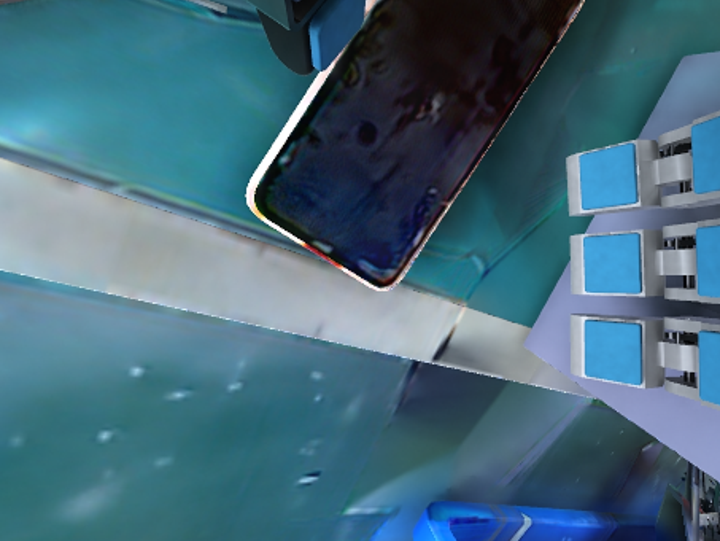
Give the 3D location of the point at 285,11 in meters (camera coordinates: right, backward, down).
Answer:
(-0.016, -0.081, -0.056)

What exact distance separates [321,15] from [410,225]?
88mm

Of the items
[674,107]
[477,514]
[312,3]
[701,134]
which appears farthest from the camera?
[477,514]

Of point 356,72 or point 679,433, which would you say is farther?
point 679,433

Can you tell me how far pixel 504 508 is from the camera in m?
0.310

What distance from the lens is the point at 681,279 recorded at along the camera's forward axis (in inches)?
7.08

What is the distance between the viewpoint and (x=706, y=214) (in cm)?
17.9

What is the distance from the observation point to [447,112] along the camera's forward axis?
0.154 meters

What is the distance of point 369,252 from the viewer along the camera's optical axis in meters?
0.158

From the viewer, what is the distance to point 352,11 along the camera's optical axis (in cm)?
10.0

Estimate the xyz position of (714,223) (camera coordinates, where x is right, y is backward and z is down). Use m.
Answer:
(0.110, -0.119, -0.015)

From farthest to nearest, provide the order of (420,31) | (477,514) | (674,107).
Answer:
(477,514) > (674,107) > (420,31)

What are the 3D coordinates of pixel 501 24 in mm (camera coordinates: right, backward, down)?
(57, -152, -99)

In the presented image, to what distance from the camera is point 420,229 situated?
0.165m

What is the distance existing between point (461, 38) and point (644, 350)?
0.134 metres

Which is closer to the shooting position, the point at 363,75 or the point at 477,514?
the point at 363,75

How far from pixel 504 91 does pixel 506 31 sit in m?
0.022

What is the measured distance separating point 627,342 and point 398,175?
0.344 feet

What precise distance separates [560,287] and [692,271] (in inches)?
3.91

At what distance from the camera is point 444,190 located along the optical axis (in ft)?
0.539

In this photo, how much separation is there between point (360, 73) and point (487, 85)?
2.27 inches

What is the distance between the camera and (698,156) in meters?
0.121

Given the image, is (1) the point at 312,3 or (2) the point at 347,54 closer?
(1) the point at 312,3
